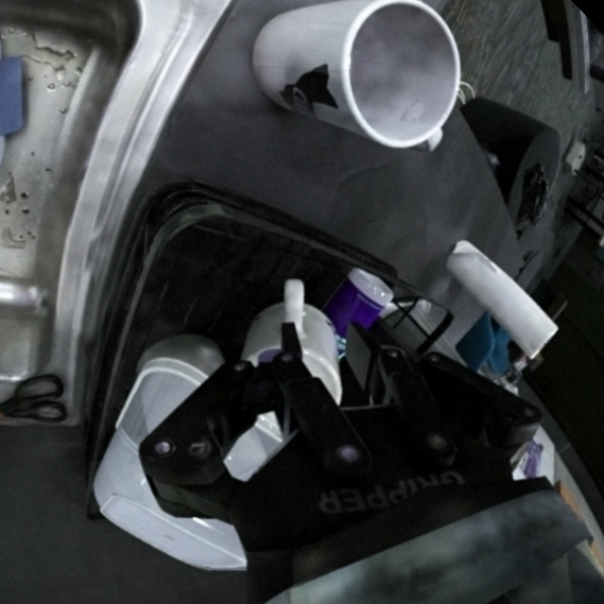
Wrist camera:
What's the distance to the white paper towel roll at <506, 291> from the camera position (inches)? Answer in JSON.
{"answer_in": 16}

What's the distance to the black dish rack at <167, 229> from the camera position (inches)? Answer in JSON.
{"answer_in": 4}

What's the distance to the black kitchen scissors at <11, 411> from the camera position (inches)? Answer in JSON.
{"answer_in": 9}

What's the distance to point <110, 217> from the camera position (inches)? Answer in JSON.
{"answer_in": 8}

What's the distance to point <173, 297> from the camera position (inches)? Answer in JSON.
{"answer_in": 10}

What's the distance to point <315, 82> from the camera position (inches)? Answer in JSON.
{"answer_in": 5}

